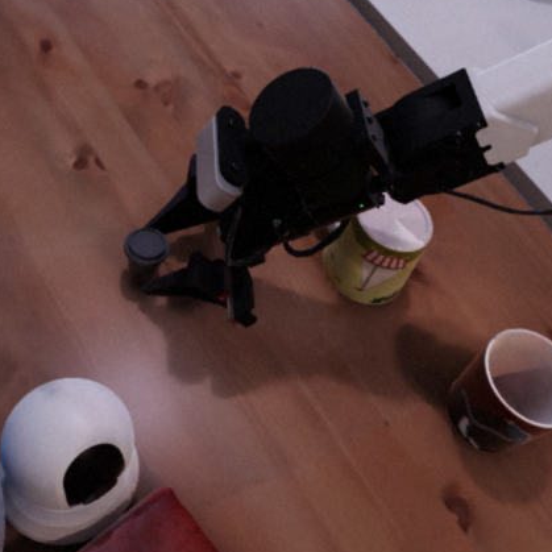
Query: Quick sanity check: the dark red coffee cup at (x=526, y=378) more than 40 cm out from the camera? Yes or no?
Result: yes
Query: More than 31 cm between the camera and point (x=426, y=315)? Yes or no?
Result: yes
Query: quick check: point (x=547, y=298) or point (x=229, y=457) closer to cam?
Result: point (x=229, y=457)
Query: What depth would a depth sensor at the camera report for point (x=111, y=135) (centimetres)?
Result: approximately 62.6 cm
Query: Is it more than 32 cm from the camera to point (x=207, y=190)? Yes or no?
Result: yes
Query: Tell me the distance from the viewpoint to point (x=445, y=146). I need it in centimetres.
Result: approximately 41.8 cm
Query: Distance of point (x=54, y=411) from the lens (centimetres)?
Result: approximately 35.9 cm
